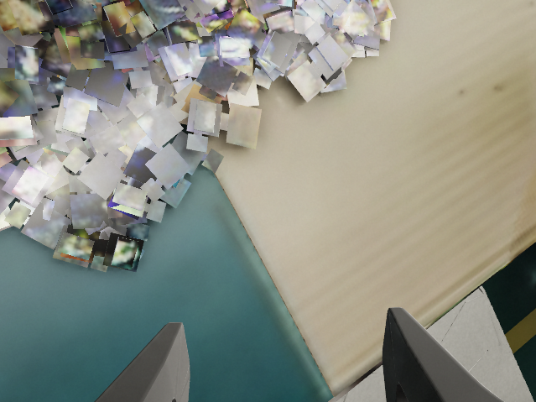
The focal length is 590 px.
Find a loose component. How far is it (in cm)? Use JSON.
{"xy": [202, 122], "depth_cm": 21.4}
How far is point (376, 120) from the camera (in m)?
0.250
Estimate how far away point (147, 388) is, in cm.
8.8
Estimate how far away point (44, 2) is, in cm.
19.5
